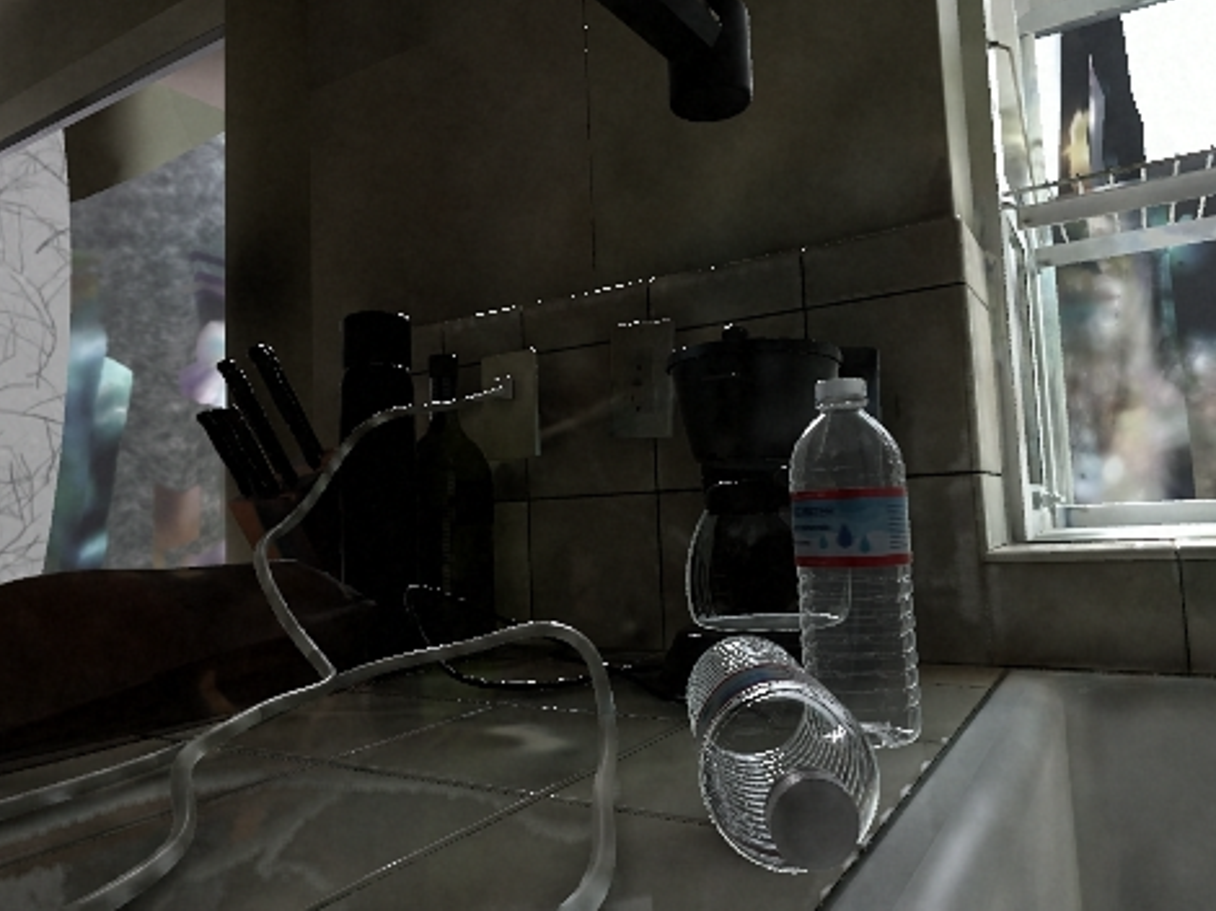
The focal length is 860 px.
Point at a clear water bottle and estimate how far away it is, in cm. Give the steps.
Position in the image: (839, 650)
Edges: (797, 575), (910, 567)
Apparent size = sqrt((910 - 797)**2 + (575 - 567)**2) = 113 px
Physical size ~ 6.0 cm
Distance from the camera = focal length * physical size / apparent size = 860 * 6.0 / 113 = 45.7 cm
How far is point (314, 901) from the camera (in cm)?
29.6
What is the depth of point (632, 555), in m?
0.84
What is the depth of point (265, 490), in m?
0.82
